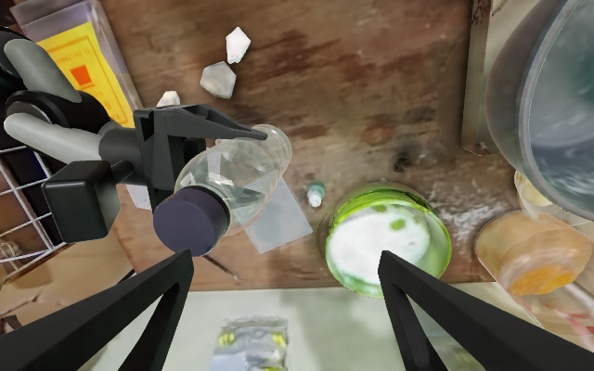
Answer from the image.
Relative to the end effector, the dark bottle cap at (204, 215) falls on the left.
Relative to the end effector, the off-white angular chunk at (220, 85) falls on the left.
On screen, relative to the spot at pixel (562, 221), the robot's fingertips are lower.
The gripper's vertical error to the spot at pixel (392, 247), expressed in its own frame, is 14.8 cm down.
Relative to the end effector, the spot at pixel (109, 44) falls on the left.
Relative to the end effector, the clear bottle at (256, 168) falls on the left.
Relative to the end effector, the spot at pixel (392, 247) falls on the right.
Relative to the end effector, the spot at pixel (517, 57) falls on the right.
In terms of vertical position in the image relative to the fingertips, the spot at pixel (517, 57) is further up.
